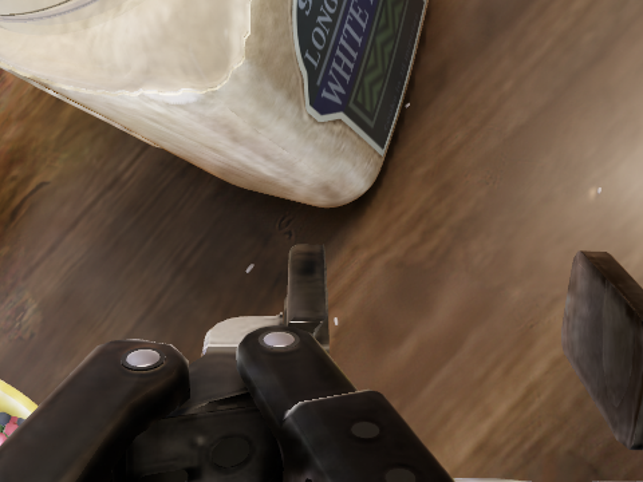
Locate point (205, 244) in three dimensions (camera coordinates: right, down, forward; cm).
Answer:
(-4.4, 0.1, 32.2)

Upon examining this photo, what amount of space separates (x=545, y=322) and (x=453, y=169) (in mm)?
61

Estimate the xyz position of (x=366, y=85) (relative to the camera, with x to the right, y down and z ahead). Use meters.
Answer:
(0.014, -0.048, 0.261)

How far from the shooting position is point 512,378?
0.898 feet

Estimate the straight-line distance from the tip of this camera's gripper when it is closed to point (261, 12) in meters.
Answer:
0.077

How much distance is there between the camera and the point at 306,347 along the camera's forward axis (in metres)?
0.118

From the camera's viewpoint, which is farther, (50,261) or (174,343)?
(50,261)

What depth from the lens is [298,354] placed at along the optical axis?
11.6 centimetres

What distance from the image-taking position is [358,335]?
0.294 m

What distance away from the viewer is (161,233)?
0.329 metres

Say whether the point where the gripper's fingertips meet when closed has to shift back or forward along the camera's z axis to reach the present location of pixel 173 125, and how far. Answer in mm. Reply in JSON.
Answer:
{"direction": "forward", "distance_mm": 46}

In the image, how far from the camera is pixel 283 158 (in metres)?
0.241

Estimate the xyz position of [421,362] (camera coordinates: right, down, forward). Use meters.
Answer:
(0.034, 0.041, 0.285)

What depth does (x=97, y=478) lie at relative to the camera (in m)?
0.096

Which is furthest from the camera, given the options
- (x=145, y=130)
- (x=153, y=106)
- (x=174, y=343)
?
(x=174, y=343)

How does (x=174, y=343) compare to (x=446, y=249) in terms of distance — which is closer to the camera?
(x=446, y=249)

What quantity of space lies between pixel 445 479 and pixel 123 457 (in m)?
0.049

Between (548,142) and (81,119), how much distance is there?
7.44 inches

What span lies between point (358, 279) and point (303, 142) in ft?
0.243

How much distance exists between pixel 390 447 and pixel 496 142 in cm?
21.3

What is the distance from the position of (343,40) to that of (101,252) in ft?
0.489

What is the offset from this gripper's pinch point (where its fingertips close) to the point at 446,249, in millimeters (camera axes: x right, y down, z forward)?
(18, -6, 119)

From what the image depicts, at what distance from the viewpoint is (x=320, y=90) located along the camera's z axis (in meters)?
0.234

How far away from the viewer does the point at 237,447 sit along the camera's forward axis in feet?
0.384

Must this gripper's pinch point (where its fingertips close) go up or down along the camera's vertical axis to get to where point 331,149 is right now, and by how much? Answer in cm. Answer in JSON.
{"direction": "up", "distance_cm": 3.6}

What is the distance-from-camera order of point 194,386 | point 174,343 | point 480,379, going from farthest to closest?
point 174,343
point 480,379
point 194,386
